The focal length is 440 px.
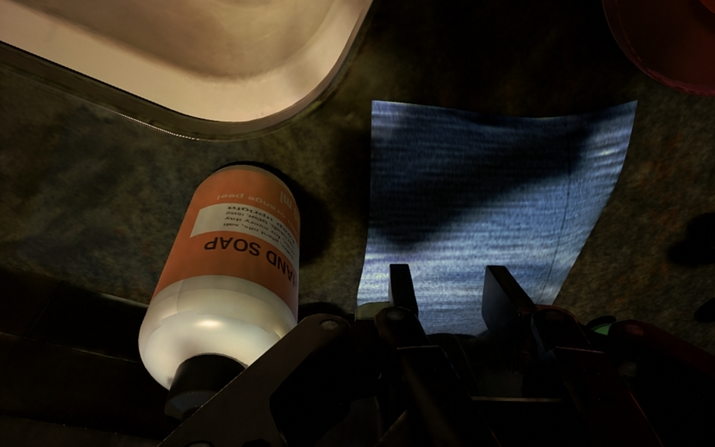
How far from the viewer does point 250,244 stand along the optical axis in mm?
199

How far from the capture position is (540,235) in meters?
0.30

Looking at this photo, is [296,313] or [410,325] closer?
[410,325]

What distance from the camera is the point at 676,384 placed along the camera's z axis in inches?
4.34

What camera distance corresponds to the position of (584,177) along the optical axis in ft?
0.93

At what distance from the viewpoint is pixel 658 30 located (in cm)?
23.3

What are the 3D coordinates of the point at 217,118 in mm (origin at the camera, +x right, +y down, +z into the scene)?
(-85, -64, 270)

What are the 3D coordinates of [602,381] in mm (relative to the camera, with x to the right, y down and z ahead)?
(49, 32, 90)

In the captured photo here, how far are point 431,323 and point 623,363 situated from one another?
22.6 cm

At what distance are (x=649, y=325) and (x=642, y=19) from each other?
0.18m

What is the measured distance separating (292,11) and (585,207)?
247 millimetres

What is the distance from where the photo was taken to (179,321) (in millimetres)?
166

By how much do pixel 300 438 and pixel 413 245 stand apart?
0.690ft

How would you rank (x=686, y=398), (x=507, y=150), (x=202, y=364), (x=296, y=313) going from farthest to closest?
(x=507, y=150) > (x=296, y=313) > (x=202, y=364) > (x=686, y=398)

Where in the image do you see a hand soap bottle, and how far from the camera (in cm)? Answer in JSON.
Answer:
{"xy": [193, 313], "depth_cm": 16.6}

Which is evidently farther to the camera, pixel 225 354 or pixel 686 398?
pixel 225 354

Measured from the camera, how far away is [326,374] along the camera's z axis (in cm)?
11.8

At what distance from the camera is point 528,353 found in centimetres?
13.1
